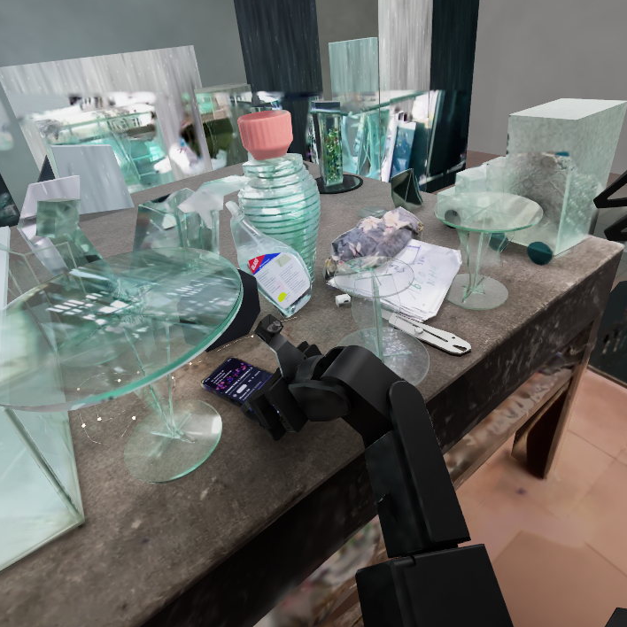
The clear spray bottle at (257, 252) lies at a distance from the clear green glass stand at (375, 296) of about 27.0 centimetres.
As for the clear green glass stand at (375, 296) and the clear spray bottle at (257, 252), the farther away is the clear spray bottle.
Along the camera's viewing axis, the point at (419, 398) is 45.2 centimetres out.
